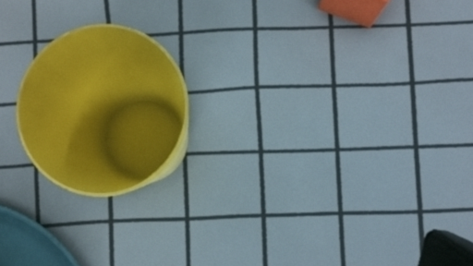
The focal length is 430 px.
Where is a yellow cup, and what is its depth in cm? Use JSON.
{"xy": [69, 107], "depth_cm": 22.6}
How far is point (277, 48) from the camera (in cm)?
26.8
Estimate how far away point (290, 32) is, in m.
0.268
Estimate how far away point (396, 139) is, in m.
0.262
